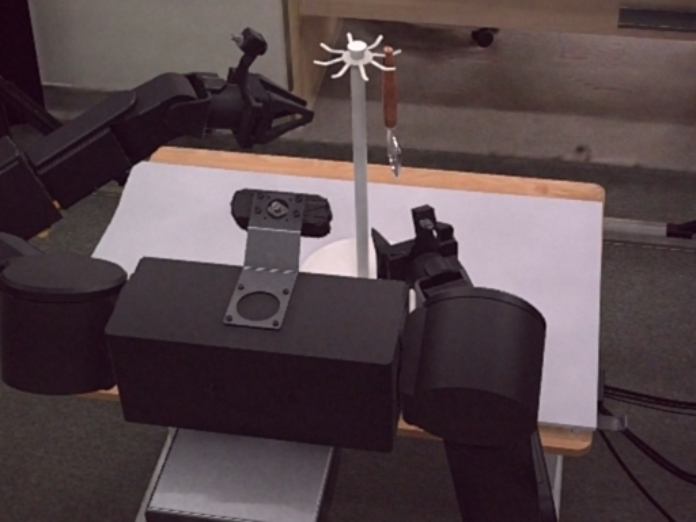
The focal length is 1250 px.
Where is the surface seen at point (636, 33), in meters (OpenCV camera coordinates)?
(0.696, -0.549, 3.015)

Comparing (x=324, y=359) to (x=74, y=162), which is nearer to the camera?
(x=324, y=359)

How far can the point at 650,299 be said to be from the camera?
2767mm

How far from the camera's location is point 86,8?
10.460 feet

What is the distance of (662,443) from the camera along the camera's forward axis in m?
2.453

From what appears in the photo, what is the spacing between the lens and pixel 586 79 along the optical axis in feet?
11.324

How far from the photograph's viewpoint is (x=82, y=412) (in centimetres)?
256.1

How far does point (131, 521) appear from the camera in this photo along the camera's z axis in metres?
2.348

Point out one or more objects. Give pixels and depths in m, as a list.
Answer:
- white utensil stand (328, 260): 1.962 m
- round-headed utensil (394, 157): 1.786 m

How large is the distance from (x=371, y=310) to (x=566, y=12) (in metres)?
2.058

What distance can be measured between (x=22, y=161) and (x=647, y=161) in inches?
80.69

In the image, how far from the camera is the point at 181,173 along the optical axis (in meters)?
2.165

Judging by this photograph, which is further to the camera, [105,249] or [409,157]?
[409,157]

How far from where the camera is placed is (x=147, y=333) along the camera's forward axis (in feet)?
3.650

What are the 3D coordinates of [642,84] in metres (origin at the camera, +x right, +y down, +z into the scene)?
(0.805, -0.482, 3.423)

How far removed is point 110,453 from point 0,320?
4.416 ft

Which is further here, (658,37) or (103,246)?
(658,37)

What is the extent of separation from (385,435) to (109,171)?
57.2 cm
